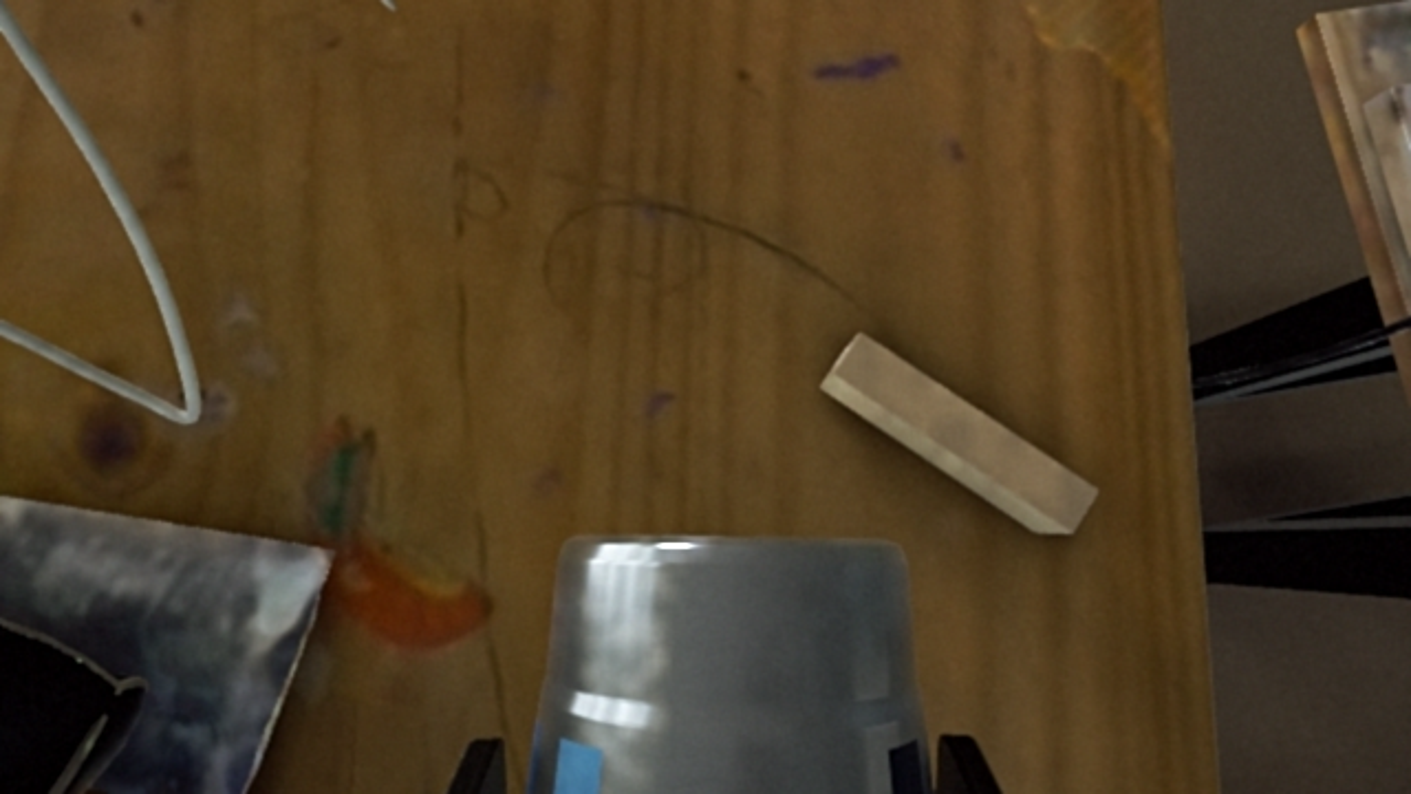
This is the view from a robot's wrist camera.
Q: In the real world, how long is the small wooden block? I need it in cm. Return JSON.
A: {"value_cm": 7.5}
